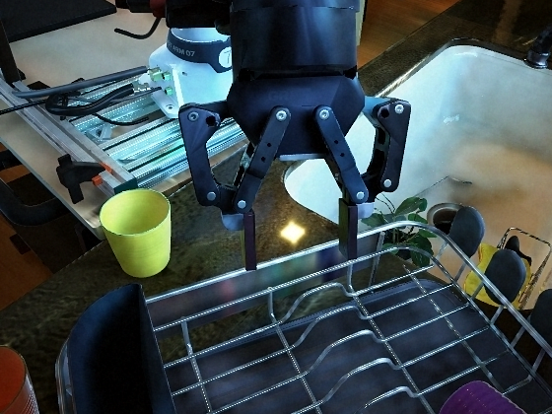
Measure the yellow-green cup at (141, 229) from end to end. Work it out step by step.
True span ~ 10.2 cm
Endpoints: (125, 191), (160, 271)
Span in the image = sqrt((160 - 125)**2 + (271 - 191)**2) = 87 px
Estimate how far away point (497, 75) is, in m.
1.212
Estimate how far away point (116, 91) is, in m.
0.912
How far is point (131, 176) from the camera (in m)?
0.819
